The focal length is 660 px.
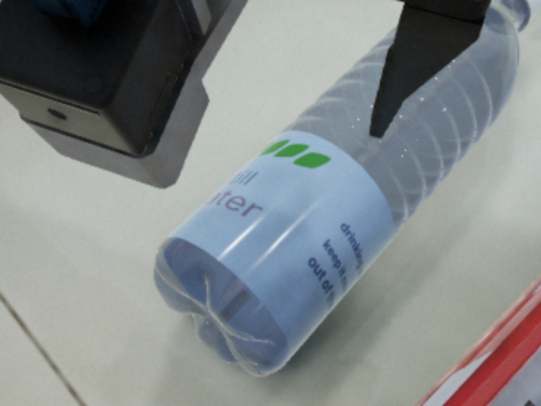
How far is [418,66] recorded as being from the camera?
7.41 inches

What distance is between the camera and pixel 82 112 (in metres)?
0.118

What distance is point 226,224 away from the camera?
279 millimetres

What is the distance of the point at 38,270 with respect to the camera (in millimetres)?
357

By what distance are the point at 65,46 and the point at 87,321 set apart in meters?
0.247

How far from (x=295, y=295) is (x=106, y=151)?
0.152 m

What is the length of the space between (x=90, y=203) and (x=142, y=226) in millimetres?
37

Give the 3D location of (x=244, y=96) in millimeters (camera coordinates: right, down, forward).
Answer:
(-17, -69, 427)

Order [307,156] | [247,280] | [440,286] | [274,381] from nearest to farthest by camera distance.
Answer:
[247,280]
[307,156]
[274,381]
[440,286]

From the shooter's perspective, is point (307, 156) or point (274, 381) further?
point (274, 381)

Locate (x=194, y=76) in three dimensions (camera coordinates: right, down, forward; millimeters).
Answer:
(-16, -27, 142)

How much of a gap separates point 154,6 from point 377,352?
9.69 inches

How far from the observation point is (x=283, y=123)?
413 millimetres

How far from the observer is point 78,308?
1.126 feet

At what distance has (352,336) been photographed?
0.331 metres

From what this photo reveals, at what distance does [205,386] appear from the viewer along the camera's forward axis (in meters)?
0.318

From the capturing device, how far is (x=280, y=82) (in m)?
0.433

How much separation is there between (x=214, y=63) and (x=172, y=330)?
0.194 meters

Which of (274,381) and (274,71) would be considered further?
(274,71)

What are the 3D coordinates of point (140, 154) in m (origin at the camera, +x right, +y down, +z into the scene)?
(-0.027, -0.010, 0.134)

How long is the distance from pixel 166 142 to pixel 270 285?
14.0 cm

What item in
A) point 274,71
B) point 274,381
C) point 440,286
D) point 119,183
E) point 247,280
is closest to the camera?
point 247,280

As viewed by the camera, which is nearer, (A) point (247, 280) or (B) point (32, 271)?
(A) point (247, 280)
